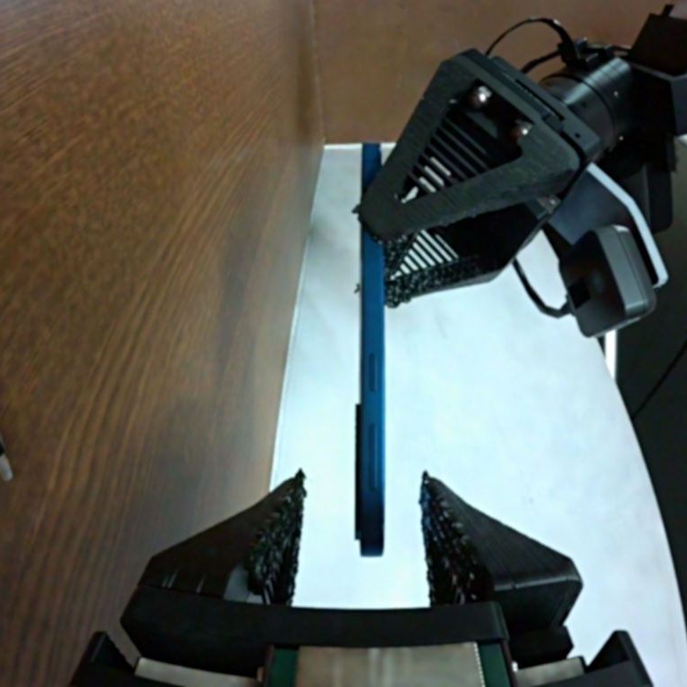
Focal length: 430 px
pixel column 208, row 348 left or right of hand = left
TCP centering move for the phone near column 370, row 348 = 0.3 centimeters right / 5.1 centimeters up
pixel column 219, row 275 lateral offset relative to the gripper = 8.4 centimeters left
pixel column 262, row 117 horizontal side vs hand = left
